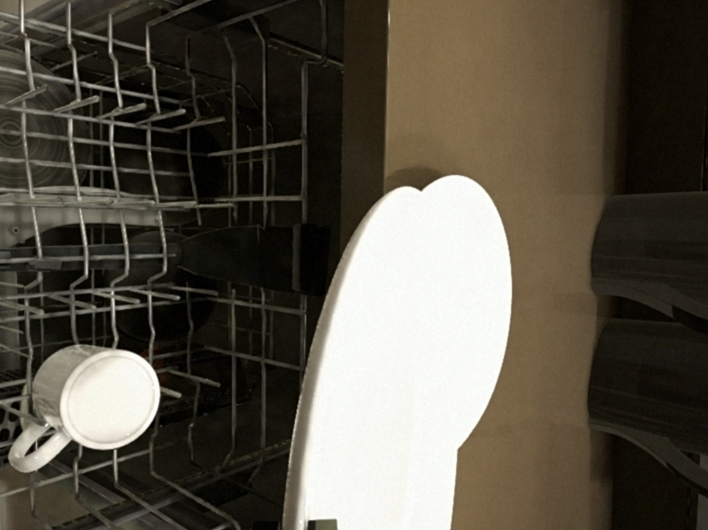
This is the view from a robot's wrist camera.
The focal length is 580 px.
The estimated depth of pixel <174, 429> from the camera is 879 millimetres.
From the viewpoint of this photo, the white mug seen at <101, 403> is 470 millimetres away.
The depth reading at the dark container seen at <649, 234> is 714 millimetres.
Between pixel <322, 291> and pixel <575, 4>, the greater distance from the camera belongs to pixel <575, 4>.
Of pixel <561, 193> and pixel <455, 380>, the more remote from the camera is pixel <561, 193>.
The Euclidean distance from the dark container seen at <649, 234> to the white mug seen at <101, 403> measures 637 millimetres.
